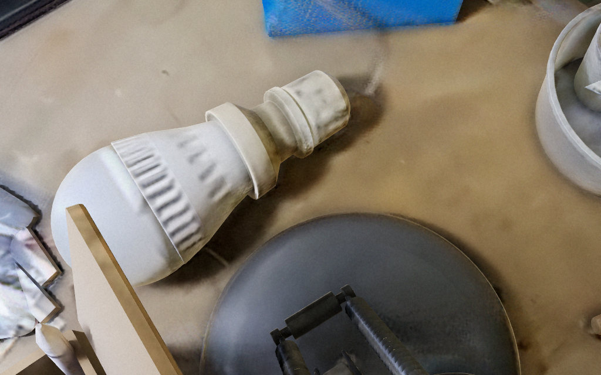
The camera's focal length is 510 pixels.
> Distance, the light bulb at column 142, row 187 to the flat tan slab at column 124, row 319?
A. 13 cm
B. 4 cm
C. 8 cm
A
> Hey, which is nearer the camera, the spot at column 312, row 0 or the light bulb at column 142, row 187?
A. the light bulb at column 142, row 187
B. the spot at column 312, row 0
A
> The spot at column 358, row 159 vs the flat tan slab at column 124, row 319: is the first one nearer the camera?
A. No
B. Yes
A
